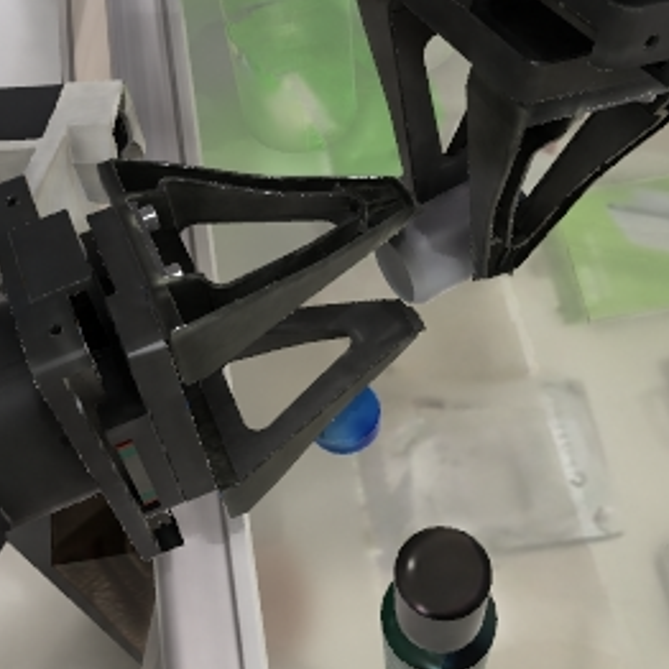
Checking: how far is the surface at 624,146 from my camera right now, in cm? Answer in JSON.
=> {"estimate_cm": 25.9}
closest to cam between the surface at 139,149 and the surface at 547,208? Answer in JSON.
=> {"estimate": "surface at 547,208"}
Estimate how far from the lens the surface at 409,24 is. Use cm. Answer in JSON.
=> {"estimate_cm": 25.2}
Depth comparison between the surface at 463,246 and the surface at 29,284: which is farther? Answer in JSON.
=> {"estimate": "surface at 463,246"}
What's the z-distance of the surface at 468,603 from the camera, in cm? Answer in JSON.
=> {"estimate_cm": 21.7}
